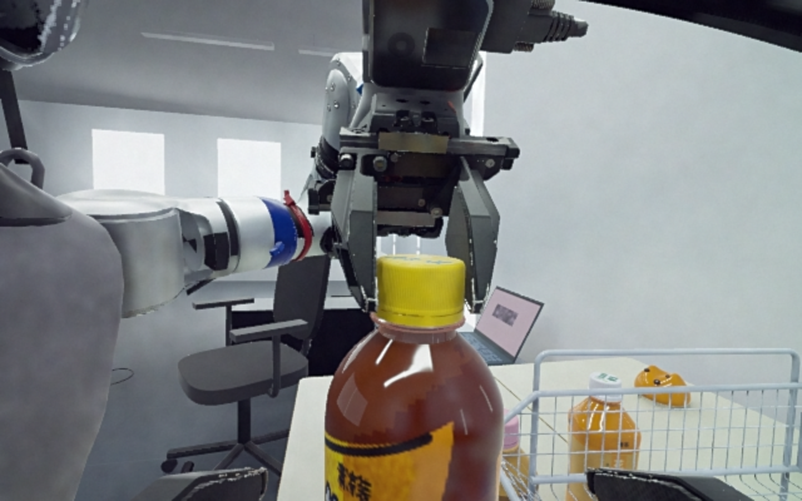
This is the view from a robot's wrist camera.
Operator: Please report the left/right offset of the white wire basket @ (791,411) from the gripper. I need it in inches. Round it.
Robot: 10 in to the right.
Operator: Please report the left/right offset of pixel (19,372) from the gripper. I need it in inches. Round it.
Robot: 5 in to the left.
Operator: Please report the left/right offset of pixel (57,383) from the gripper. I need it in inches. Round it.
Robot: 6 in to the left.
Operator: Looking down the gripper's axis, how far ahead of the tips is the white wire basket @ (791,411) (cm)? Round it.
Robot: 14 cm forward.
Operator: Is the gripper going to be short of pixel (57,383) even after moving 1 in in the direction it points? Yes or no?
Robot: Yes.
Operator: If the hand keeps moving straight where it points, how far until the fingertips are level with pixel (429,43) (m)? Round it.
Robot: About 0.04 m, forward only.
